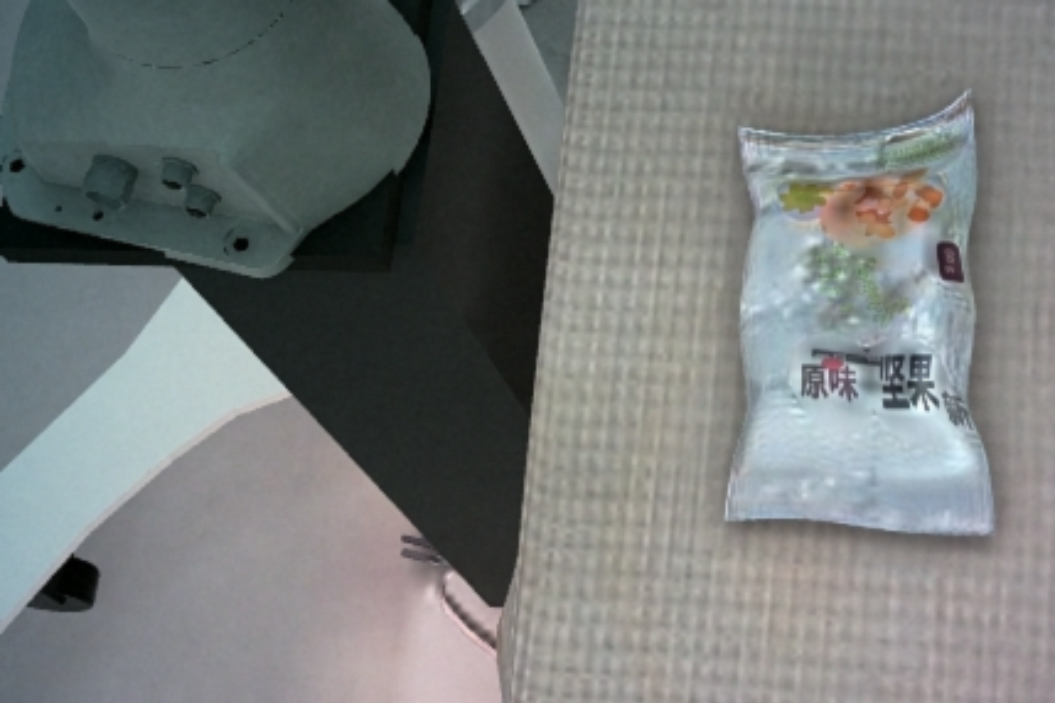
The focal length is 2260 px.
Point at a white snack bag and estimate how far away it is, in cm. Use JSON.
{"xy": [852, 409], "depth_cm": 100.5}
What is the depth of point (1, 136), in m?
1.145
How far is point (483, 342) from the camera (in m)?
1.231
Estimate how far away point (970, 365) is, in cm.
101.8
